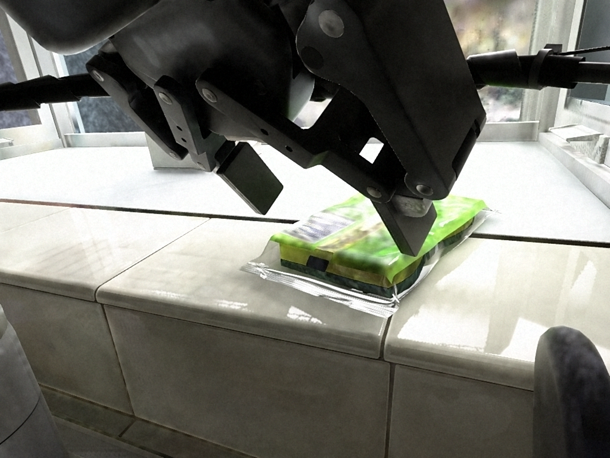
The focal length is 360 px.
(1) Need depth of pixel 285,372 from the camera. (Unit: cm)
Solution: 16
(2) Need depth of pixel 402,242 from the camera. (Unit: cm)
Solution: 14
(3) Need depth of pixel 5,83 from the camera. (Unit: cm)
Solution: 15
